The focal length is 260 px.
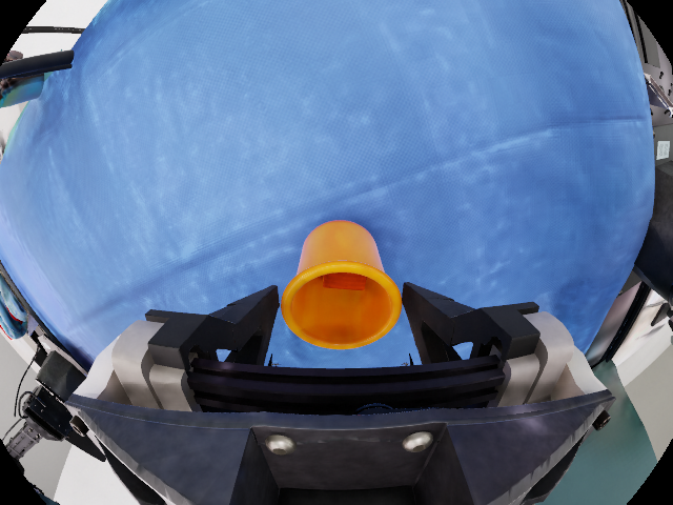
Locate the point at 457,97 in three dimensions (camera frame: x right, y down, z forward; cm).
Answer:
(7.2, -9.2, 12.7)

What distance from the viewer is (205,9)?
94 mm

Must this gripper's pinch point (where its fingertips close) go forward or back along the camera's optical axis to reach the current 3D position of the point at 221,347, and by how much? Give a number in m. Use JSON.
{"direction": "back", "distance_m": 0.066}

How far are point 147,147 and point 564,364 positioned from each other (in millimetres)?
236

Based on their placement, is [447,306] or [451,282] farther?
[451,282]

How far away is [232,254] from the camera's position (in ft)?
0.60

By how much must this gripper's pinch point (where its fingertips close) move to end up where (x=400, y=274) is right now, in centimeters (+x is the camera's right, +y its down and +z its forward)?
(4.5, -1.0, 5.1)

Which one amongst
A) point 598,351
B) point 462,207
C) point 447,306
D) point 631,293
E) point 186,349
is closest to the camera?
point 186,349

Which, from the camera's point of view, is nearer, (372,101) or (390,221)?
(372,101)

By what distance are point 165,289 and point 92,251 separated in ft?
0.31

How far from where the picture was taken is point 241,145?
0.469 feet

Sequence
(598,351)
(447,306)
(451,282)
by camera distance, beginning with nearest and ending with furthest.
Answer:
(447,306) < (451,282) < (598,351)

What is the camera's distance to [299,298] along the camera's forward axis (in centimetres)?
14.6

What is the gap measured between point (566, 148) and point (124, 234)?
0.35m

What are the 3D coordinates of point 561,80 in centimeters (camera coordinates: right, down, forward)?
(15.0, -11.5, 10.4)

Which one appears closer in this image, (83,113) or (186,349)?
(186,349)

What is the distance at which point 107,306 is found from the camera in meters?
0.22

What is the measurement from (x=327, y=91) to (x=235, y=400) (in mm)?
147

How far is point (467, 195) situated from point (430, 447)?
162 millimetres

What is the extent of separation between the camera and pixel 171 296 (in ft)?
0.68

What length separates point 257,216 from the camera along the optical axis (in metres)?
0.17

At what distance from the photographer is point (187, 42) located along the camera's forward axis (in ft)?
0.34

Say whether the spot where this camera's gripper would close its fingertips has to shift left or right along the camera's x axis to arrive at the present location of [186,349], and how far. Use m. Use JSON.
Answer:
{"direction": "left", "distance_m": 0.041}

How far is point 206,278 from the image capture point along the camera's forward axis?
0.642 feet

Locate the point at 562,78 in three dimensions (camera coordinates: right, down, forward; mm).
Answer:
(151, -116, 103)

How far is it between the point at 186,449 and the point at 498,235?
213 mm

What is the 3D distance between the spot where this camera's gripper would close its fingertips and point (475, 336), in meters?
0.08
